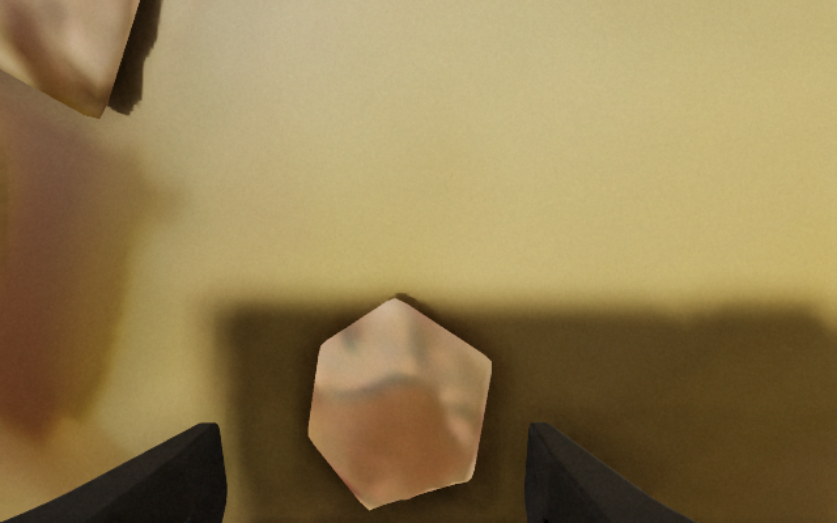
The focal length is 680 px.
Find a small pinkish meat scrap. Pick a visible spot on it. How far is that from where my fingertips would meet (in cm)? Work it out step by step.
Where the fingertips would meet: at (375, 456), depth ≈ 10.6 cm
Small pinkish meat scrap: at (378, 382), depth ≈ 10.5 cm
Ahead = object depth - fingertip depth = 10.5 - 10.6 = -0.1 cm
Right of the fingertips ≈ 0.1 cm
Down from the fingertips ≈ -1.2 cm
Total distance = sqrt(ahead^2 + right^2 + down^2) = sqrt((-0.1)^2 + 0.1^2 + (-1.2)^2) = 1.2 cm
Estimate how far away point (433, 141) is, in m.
0.096
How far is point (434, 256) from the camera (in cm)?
10.3
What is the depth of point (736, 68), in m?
0.092
